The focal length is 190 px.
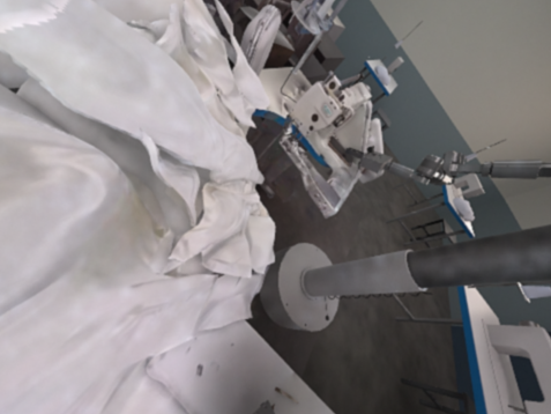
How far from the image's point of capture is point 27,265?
6.12 inches

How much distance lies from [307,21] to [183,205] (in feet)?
2.37

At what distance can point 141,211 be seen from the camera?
24.5cm

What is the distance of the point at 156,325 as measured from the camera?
292 millimetres

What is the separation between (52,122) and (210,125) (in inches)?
6.45

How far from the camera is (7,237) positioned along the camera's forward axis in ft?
0.48

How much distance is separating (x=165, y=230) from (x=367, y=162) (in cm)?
77.1

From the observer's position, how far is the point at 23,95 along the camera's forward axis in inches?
7.61

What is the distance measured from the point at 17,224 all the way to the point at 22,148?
5.7 cm

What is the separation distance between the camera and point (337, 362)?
138.5 centimetres

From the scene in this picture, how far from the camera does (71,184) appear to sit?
164mm

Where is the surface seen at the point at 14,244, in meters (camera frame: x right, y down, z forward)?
(-0.196, 0.029, 0.149)

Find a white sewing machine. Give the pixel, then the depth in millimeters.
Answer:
(313,108), 582 millimeters

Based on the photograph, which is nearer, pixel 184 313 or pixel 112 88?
pixel 112 88

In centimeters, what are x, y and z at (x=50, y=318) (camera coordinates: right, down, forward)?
(-22.2, 11.0, 19.4)

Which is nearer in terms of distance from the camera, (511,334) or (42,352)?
(42,352)

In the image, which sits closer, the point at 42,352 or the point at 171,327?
the point at 42,352

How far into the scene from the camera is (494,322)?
1386mm
